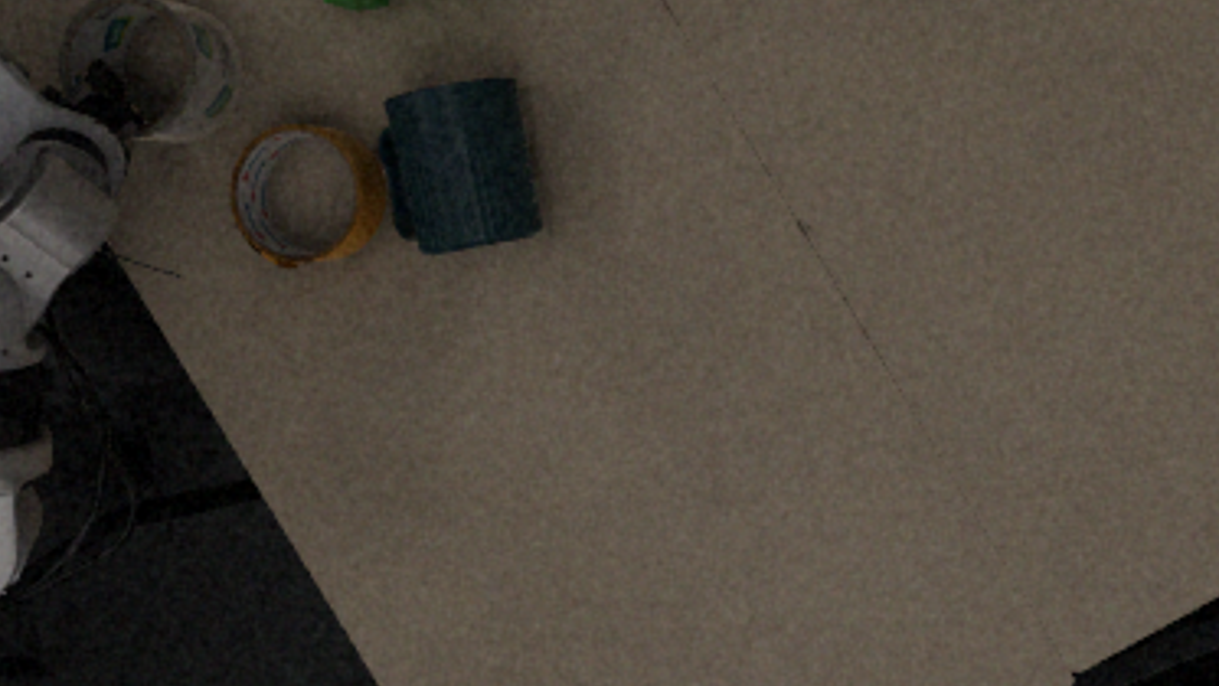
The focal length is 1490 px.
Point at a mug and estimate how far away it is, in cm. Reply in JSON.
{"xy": [475, 151], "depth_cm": 88.4}
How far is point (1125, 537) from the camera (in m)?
0.931
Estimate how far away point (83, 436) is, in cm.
139.4
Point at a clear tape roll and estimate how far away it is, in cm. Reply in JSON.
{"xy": [217, 57], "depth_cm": 94.3}
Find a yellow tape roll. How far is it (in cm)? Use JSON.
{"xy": [246, 168], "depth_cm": 94.3}
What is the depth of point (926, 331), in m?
0.936
